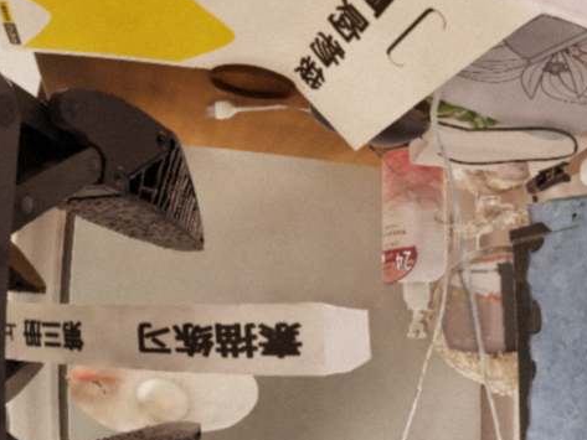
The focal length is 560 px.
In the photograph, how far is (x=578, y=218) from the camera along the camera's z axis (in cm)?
41.2

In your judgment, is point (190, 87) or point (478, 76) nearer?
point (478, 76)

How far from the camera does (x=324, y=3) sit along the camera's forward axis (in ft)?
0.99

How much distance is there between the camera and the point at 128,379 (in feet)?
0.77

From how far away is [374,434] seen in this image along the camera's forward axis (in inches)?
22.38

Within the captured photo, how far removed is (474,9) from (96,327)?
0.689 ft

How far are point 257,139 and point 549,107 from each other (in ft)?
0.96

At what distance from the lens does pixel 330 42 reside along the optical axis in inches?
13.27

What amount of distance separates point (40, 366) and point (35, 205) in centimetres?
15.8

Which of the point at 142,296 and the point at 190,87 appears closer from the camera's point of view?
the point at 190,87

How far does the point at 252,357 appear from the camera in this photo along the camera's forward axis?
171 mm

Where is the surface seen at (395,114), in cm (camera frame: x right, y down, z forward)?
(6.3, -6.7, 34.1)

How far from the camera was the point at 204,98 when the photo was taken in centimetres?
45.1

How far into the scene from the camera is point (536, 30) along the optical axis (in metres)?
0.26

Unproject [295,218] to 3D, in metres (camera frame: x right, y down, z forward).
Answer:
(0.003, -0.001, 0.590)

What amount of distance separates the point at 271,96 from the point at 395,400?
0.36 metres

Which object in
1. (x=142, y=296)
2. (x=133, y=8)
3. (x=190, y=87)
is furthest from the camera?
(x=142, y=296)
